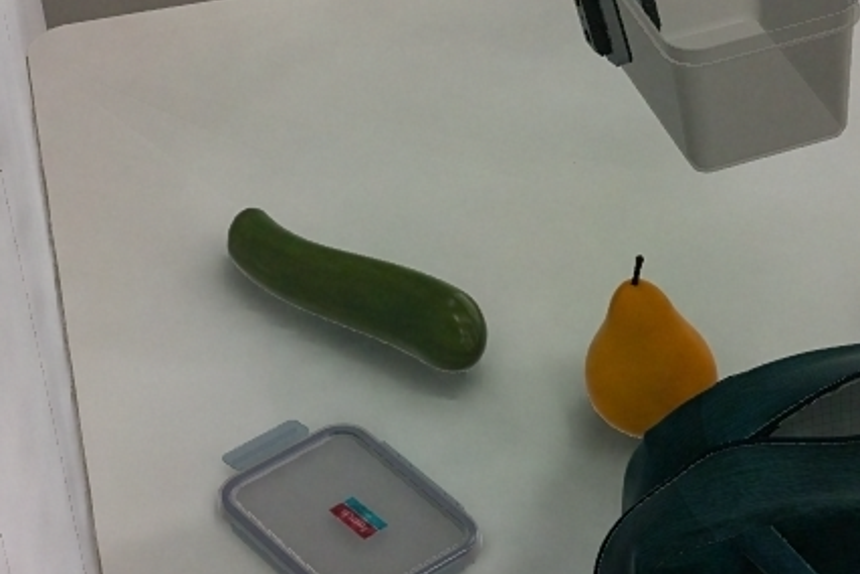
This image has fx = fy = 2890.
real distance the orange yellow pear at (622, 358) to the lunch box lid at (317, 518) (feet) = 0.6
